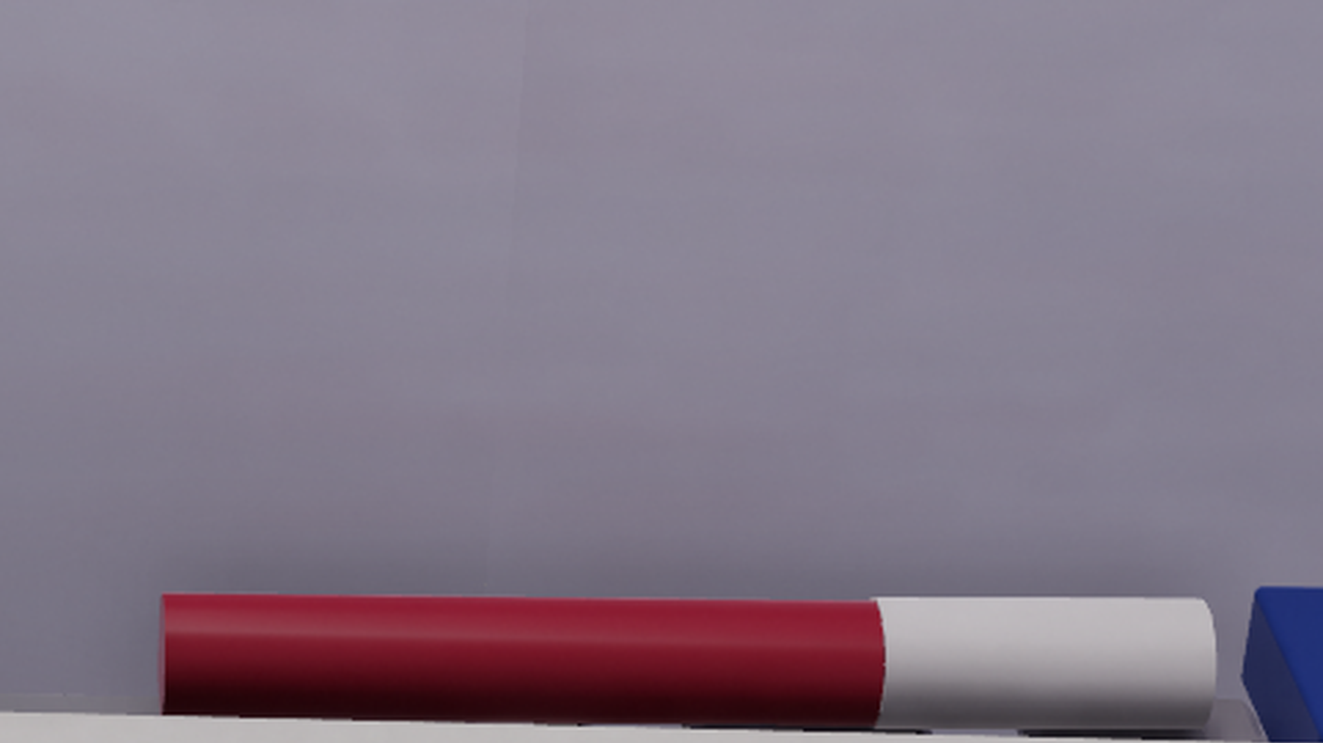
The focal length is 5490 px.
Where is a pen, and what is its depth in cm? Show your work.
Position in the image: (303, 670)
Endpoints: (157, 658), (1215, 664)
Size in pixels = sqrt((1215 - 157)^2 + (664 - 658)^2) = 1058 px
True size ≈ 9.1 cm
Depth = focal length * true size / size in pixels = 5490 * 9.1 / 1058 = 47.2 cm
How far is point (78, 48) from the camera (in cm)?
48.1
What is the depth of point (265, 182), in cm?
49.0
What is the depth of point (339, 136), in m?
0.49
